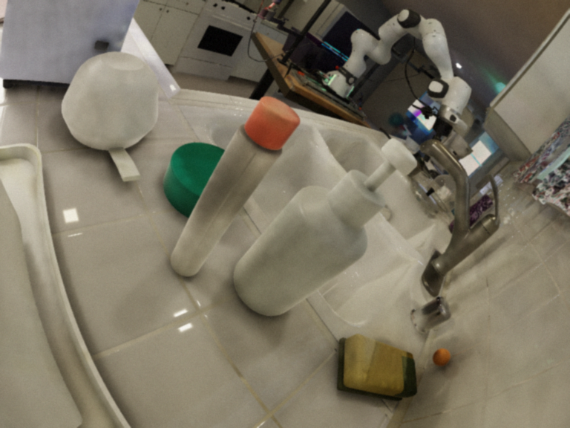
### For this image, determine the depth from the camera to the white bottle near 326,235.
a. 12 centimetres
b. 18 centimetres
b

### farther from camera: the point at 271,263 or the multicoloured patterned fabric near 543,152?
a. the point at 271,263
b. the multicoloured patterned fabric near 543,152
b

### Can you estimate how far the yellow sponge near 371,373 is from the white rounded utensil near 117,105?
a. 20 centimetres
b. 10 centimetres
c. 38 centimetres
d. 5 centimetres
c

